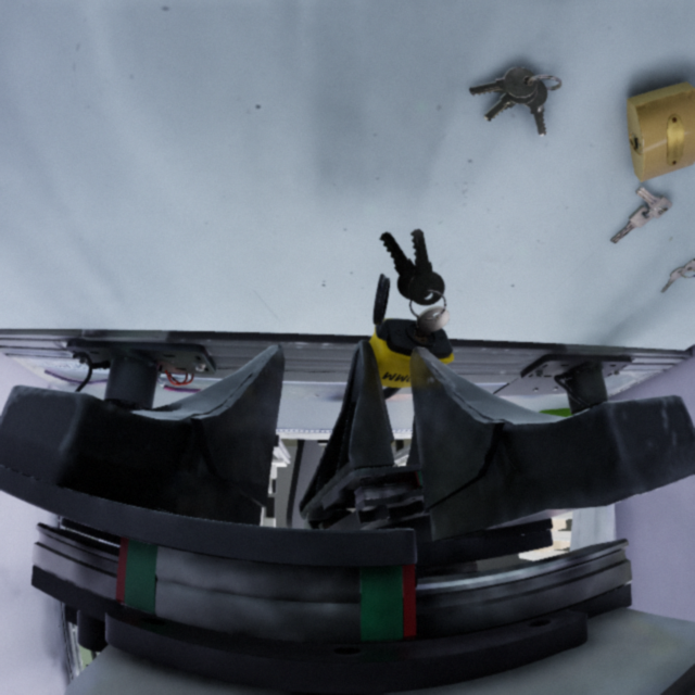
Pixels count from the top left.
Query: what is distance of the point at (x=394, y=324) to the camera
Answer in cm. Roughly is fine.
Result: ~19 centimetres
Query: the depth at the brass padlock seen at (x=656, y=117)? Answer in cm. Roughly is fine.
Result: ~9 centimetres
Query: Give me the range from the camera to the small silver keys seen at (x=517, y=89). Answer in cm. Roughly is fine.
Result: ~11 centimetres
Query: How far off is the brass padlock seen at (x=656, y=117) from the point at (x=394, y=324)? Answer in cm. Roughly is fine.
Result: ~19 centimetres
